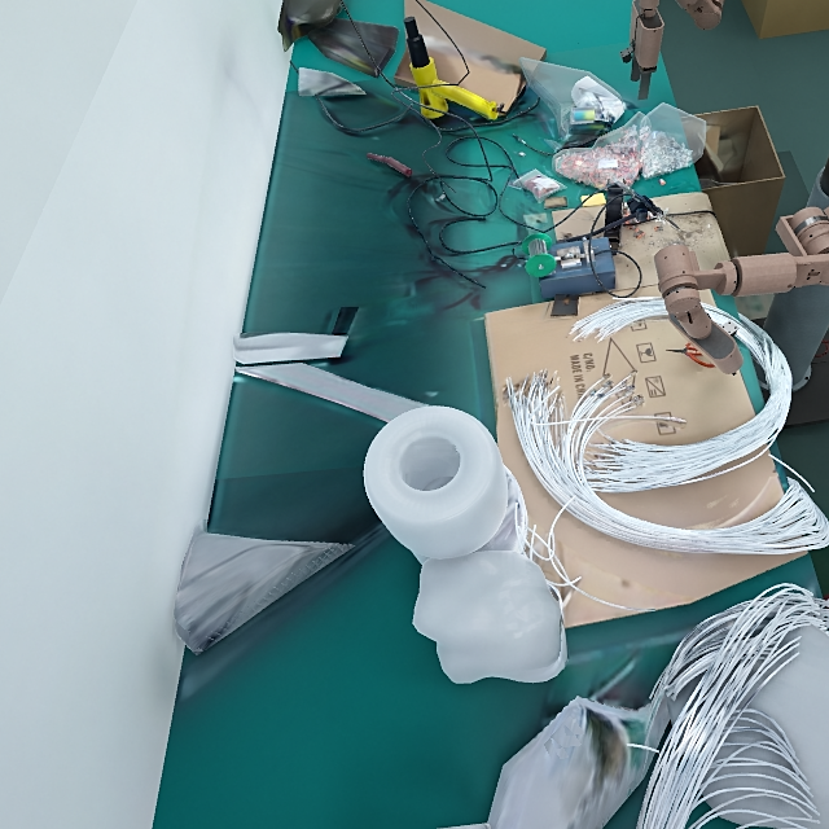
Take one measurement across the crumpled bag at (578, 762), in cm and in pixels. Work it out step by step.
Real size: about 23.0 cm
Edge pixels: (506, 762), (651, 762)
Size in the image = 651 - 506 = 145 px
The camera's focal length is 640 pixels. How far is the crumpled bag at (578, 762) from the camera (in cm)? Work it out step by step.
Distance from the camera = focal length * real size / size in the image = 640 * 23.0 / 145 = 101.5 cm
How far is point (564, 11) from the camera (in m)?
2.23
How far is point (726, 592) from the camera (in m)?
1.15
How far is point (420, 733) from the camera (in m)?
1.09
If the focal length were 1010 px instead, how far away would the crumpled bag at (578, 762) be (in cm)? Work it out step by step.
Distance from the camera = focal length * real size / size in the image = 1010 * 23.0 / 145 = 160.2 cm
